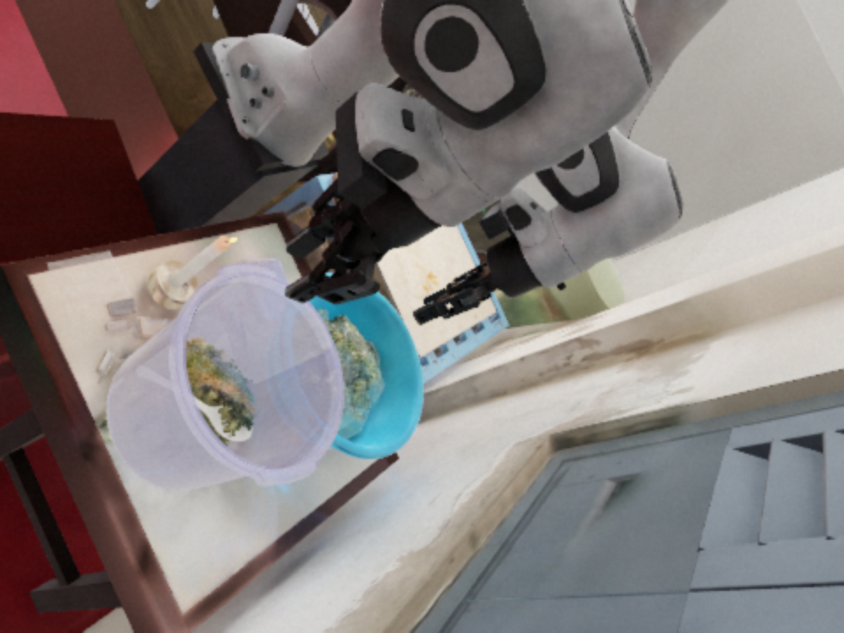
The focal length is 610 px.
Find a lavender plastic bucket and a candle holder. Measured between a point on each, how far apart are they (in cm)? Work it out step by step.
Lavender plastic bucket: pixel (285, 340), depth ~ 68.5 cm
Candle holder: pixel (173, 283), depth ~ 72.1 cm
Difference across the image ~ 15.0 cm
Depth difference = 72.1 - 68.5 = 3.6 cm
Distance = sqrt(difference across the image**2 + depth difference**2) = sqrt(15.0**2 + 3.6**2) = 15.4 cm
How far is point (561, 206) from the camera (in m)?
0.717
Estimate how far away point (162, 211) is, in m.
1.104
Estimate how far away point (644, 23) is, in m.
0.702
